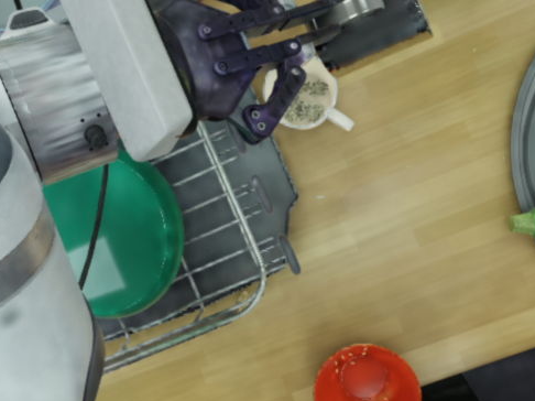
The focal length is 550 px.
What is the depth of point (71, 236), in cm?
56.7
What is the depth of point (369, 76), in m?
0.600
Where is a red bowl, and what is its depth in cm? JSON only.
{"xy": [361, 371], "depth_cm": 61.8}
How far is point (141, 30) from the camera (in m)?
0.258
